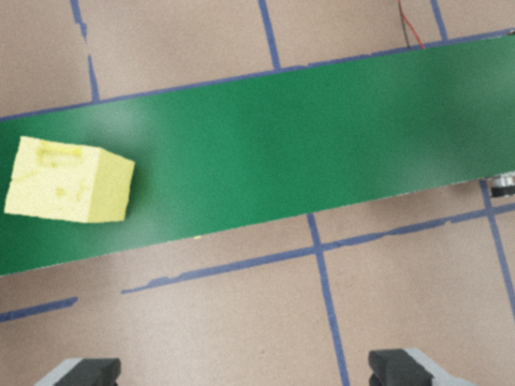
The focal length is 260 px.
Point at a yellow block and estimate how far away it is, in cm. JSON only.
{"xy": [78, 171], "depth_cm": 19.6}
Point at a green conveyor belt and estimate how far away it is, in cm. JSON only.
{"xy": [412, 117], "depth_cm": 27.4}
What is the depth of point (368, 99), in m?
0.273
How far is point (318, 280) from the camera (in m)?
0.326
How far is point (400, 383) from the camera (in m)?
0.066
